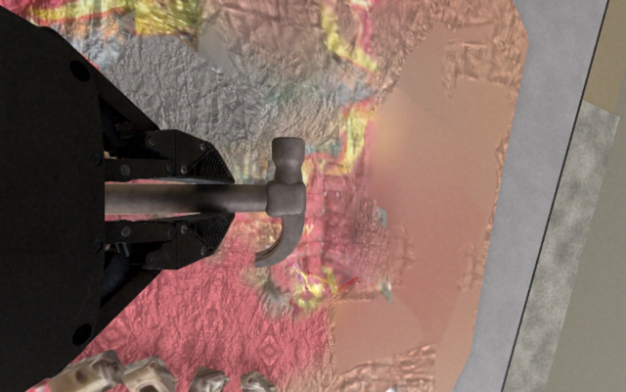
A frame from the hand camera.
**Please tell me whether the surface at (363, 355) or the surface at (282, 23) is farther from the camera.**
The surface at (363, 355)

**Please tell me whether the surface at (407, 253) or the surface at (277, 1) is farther from the camera.**
The surface at (407, 253)

**Please tell me whether the surface at (97, 13) or the surface at (481, 18) is farther from the camera.**
The surface at (481, 18)

